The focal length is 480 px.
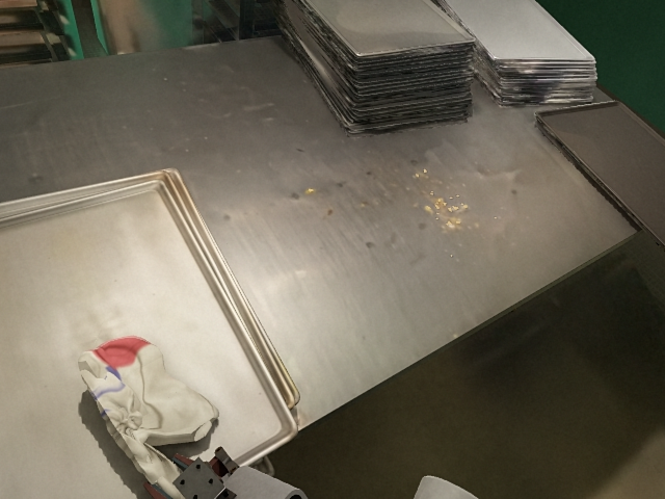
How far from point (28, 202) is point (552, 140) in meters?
1.130

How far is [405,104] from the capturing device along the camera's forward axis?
3.537 ft

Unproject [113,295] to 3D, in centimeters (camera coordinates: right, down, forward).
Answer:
(-28.9, 6.1, 64.7)

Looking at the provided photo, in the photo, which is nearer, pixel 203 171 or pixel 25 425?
pixel 25 425

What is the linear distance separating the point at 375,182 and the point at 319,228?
0.595 feet

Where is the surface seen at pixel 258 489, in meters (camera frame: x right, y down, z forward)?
(-0.060, 0.193, 0.389)

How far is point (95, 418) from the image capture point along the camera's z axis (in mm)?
551

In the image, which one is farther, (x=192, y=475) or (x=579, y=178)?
(x=579, y=178)

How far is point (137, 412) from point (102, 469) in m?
0.071

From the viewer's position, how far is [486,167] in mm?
1075

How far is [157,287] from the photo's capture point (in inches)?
26.24

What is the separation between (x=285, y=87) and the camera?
3.649 feet

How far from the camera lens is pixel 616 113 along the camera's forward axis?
4.243 ft

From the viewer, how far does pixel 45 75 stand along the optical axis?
3.213ft

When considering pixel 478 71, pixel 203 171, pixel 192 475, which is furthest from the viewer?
pixel 478 71

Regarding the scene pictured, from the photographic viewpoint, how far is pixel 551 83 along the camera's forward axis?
4.185 feet

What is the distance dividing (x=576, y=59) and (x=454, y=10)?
0.346 metres

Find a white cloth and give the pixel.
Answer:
[127, 410]
